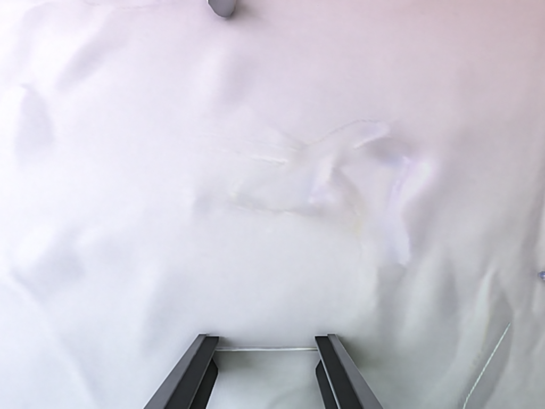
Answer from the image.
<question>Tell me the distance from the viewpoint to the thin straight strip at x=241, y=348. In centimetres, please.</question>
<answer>9.7 cm.</answer>
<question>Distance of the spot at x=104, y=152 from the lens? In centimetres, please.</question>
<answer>10.9 cm.</answer>
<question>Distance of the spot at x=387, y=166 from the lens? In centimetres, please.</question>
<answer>10.8 cm.</answer>
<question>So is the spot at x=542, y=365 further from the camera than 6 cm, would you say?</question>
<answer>Yes.</answer>
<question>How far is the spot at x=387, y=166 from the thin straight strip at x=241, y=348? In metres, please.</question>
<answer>0.139 m.</answer>
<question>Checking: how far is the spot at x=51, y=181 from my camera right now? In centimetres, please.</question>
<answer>10.7 cm.</answer>
